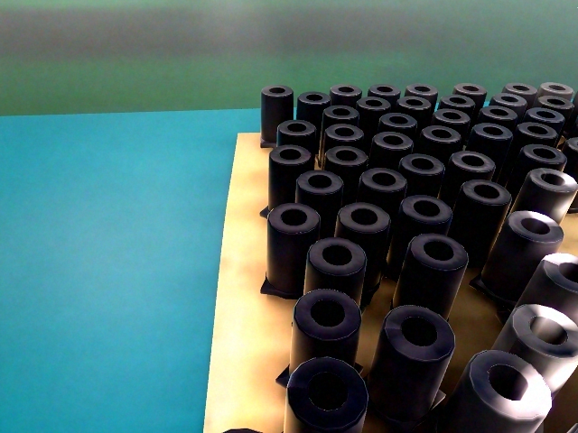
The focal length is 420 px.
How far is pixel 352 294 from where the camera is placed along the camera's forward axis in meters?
0.136

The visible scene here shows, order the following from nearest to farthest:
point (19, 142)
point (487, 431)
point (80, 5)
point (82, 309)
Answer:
point (487, 431) → point (82, 309) → point (19, 142) → point (80, 5)

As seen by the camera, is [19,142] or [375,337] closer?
[375,337]

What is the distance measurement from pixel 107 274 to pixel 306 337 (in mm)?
106

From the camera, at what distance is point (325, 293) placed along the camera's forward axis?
0.404 ft

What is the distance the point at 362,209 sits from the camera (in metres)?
0.156

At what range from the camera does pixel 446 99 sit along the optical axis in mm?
240

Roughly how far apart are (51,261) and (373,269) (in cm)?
13.8

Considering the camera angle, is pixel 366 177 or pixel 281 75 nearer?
pixel 366 177

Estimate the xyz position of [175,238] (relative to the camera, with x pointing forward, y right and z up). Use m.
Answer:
(0.198, -0.053, -0.010)

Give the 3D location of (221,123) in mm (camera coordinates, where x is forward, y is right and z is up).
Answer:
(296, -47, 66)

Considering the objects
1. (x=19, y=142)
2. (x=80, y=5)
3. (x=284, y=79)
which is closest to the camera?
(x=19, y=142)

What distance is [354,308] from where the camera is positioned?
0.119 metres

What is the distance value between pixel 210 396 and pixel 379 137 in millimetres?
135

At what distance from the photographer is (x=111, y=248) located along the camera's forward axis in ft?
0.630

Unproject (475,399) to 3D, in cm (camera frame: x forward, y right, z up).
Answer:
(10.0, 4.4, -4.3)

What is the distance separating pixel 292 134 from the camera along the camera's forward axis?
202 millimetres

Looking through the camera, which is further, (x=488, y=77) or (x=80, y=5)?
(x=80, y=5)

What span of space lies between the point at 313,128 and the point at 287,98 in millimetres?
44

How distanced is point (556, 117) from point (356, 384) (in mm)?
199

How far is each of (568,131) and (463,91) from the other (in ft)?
0.275

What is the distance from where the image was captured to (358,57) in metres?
0.446

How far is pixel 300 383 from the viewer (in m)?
0.100
